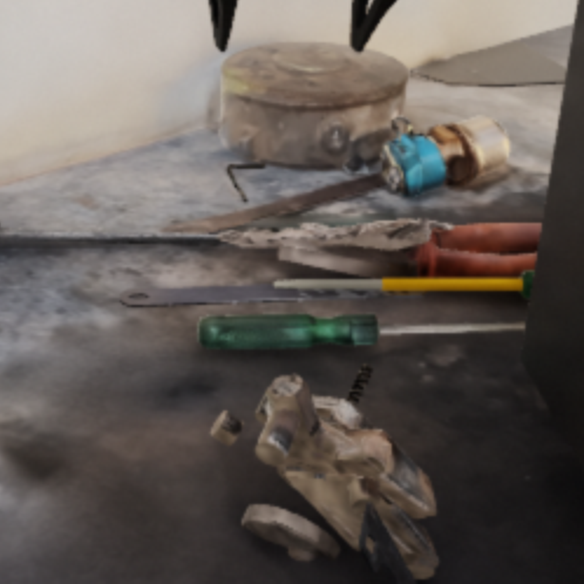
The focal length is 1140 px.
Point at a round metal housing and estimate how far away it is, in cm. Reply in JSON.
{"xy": [282, 87], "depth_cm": 87.7}
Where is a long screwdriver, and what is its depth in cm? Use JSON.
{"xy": [343, 327], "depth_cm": 63.4}
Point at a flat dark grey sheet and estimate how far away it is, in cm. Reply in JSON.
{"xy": [484, 64], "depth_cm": 116.6}
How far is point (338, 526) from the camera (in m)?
0.477
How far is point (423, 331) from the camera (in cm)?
64.4
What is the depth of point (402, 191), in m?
0.844
